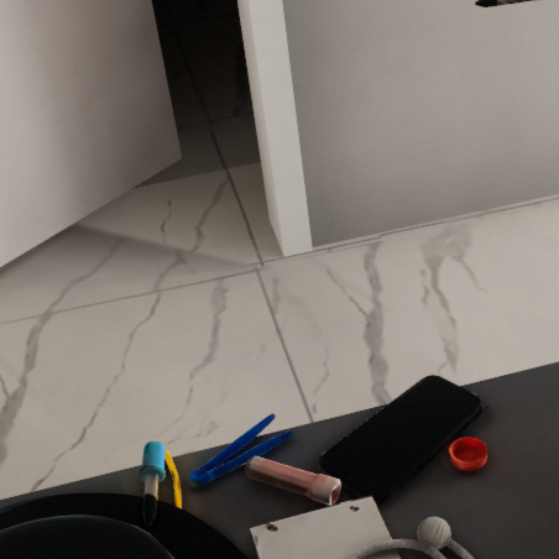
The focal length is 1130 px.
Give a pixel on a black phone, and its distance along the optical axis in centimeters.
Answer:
[418, 417], 105.8 centimeters

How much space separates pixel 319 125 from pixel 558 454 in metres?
1.621

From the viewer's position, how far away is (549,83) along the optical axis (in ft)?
8.547

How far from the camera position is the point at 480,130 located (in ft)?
8.646

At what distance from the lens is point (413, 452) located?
1021mm

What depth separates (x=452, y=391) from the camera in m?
1.082

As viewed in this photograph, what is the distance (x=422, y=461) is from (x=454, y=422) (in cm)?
5.9

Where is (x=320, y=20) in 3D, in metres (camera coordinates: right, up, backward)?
(0.088, 0.549, -2.406)

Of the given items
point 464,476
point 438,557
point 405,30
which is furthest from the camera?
point 405,30

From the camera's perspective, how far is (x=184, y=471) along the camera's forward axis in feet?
3.444

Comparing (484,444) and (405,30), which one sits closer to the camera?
(484,444)

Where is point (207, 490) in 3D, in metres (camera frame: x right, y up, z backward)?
(-0.066, -0.193, -1.026)

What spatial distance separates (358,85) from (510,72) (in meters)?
0.359

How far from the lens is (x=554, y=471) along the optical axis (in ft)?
3.256

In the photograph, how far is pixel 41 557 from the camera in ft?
2.640

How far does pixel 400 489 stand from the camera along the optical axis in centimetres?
99.5

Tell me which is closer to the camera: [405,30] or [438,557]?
[438,557]

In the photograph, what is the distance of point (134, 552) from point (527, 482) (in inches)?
14.53
